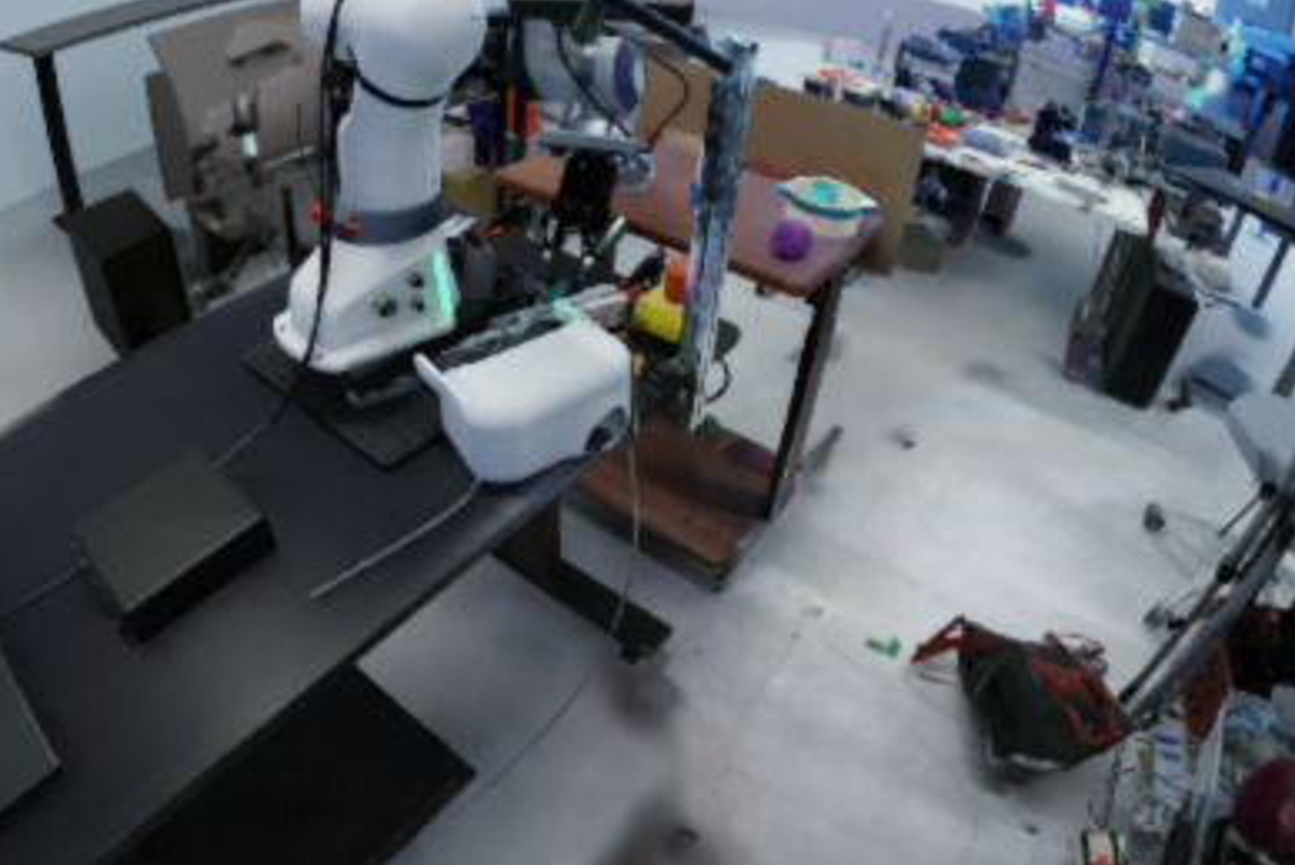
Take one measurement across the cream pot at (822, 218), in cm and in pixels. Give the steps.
Real size ~ 14.0 cm
Edges: (778, 183), (857, 223)
Apparent size = sqrt((857 - 778)**2 + (223 - 183)**2) = 89 px
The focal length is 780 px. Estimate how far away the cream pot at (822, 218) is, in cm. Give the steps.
Depth = focal length * real size / apparent size = 780 * 14.0 / 89 = 122.7 cm
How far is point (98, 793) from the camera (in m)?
0.44
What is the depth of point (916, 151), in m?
1.24
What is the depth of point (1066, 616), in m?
1.55
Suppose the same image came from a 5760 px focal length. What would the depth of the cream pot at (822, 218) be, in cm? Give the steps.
Depth = focal length * real size / apparent size = 5760 * 14.0 / 89 = 906.1 cm
